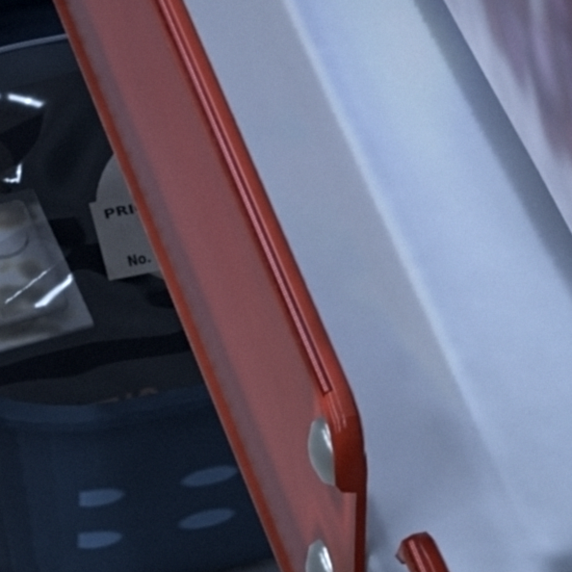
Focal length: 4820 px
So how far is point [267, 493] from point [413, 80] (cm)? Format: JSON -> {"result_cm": 7}
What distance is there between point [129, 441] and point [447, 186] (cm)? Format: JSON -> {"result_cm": 35}
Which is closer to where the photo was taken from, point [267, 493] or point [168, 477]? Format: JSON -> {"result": "point [267, 493]"}
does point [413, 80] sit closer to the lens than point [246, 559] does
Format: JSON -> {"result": true}
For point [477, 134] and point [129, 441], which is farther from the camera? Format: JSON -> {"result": "point [129, 441]"}
